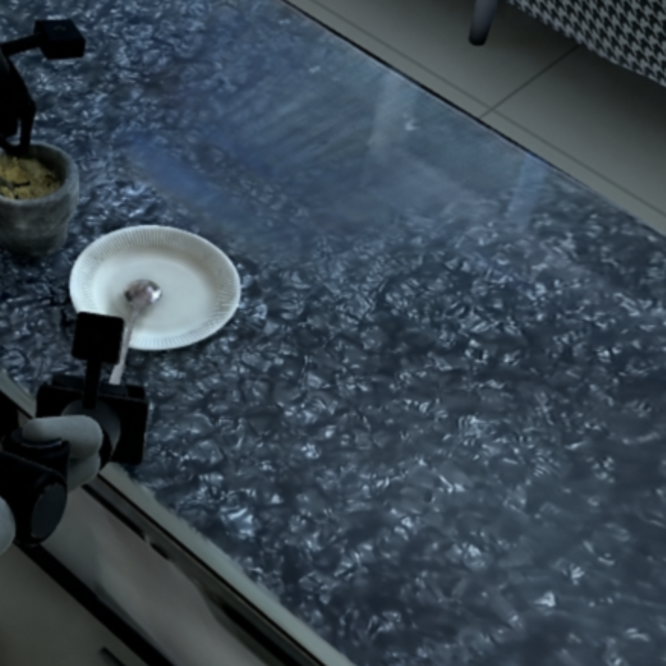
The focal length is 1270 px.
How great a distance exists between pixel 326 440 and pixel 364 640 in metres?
0.226

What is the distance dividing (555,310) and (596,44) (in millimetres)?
919

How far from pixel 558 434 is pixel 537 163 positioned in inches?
16.80

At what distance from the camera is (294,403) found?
51.72 inches

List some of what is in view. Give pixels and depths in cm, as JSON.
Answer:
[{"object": "dark grey stone mortar", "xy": [3, 169], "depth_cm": 138.1}]

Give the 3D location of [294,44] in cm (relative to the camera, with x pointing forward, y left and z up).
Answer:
(171.5, 5.2, 38.2)

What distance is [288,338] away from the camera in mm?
1372

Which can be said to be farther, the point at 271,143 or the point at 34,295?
the point at 271,143

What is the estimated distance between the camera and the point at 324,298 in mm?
1417

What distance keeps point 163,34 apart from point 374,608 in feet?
2.878

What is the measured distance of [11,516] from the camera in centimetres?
97.5

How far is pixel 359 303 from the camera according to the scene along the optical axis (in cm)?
141.9

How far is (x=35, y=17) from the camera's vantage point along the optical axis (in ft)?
5.534

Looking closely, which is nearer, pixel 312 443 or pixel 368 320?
pixel 312 443

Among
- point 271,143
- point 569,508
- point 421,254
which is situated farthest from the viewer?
point 271,143

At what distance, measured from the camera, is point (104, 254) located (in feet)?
4.609

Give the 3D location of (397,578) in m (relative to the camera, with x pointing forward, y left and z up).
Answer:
(1.190, -0.061, -0.231)

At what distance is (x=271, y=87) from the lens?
165.0 centimetres
